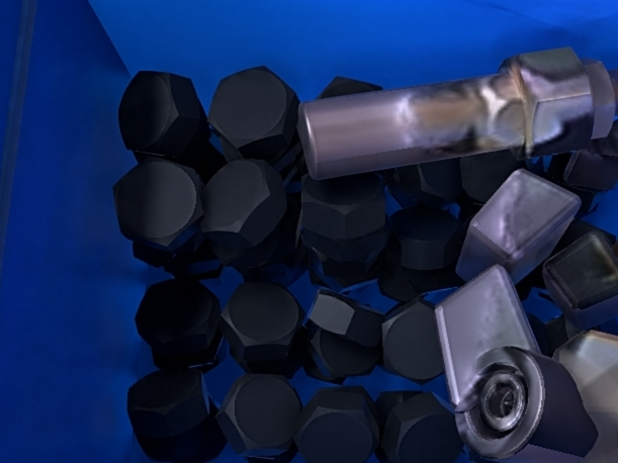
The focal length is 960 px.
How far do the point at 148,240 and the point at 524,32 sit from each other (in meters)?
0.099

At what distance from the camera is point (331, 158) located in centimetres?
19.9

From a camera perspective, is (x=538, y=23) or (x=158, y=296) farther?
(x=158, y=296)

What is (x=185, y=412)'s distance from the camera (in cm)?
23.9

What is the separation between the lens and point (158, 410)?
0.237 m

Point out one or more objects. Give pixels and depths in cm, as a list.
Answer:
- metal fitting (601,389): 18.5 cm

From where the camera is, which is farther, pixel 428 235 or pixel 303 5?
pixel 428 235

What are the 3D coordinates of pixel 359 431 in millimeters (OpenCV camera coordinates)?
(13, 49, 237)

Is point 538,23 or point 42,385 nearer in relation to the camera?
point 42,385

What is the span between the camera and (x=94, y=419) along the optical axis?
235 millimetres

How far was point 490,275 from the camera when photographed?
0.202m

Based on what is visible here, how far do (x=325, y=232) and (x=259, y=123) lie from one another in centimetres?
2.9

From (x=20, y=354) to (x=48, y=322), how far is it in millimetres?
16

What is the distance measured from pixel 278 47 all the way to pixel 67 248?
0.234 feet

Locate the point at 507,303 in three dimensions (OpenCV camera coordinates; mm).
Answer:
(41, 15, 198)

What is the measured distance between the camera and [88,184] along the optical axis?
22.3 centimetres

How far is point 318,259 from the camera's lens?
0.248 m

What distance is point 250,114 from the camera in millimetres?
223
